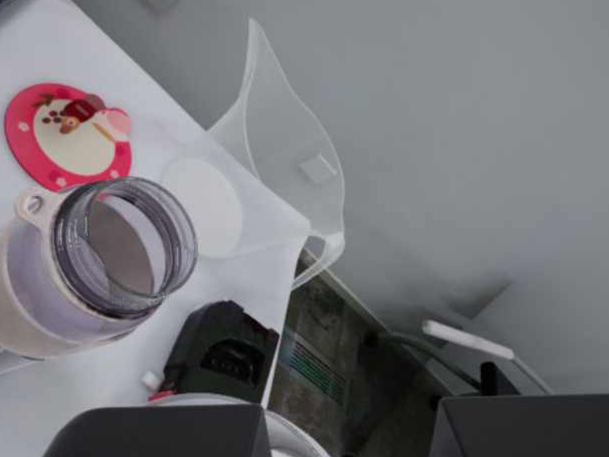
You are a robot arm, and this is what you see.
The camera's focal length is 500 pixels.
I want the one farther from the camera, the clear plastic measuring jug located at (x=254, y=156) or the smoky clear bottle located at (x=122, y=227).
The clear plastic measuring jug is more distant.
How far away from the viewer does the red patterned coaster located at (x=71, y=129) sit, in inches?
Estimated at 17.6in.
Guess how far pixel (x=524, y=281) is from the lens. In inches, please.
Pixel (x=524, y=281) sits about 69.0in away.
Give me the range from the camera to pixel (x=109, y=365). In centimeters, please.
Close to 41.2cm.
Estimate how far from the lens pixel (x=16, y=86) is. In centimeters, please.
I'd say 42.4cm.
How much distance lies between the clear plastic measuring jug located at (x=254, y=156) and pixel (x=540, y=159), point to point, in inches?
About 42.3in apart.
